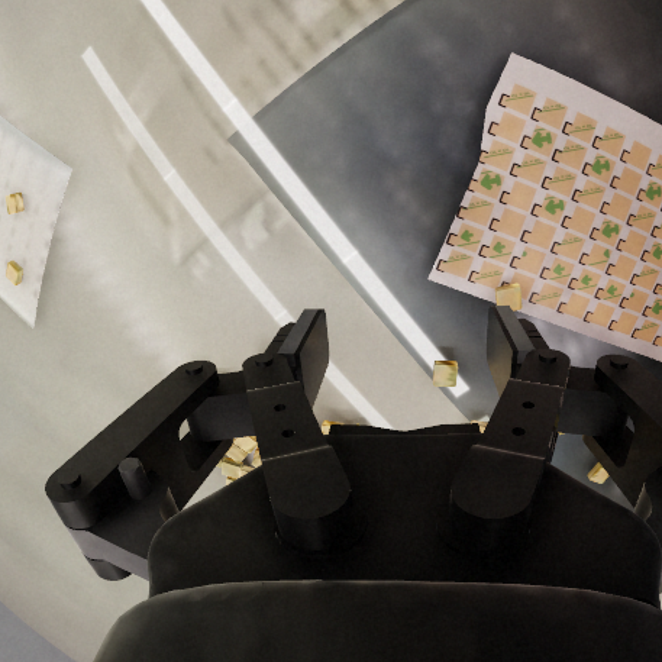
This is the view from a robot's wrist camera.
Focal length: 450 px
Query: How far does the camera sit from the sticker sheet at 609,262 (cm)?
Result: 16.4 cm
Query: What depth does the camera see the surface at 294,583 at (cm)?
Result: 3.3 cm
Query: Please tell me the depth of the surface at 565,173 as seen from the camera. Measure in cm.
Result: 15.2 cm
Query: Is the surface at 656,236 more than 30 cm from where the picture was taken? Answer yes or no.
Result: no
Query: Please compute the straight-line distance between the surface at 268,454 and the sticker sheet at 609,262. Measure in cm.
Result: 16.5 cm
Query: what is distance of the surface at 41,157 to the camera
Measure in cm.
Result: 18.8 cm
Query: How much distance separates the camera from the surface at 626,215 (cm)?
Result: 15.4 cm
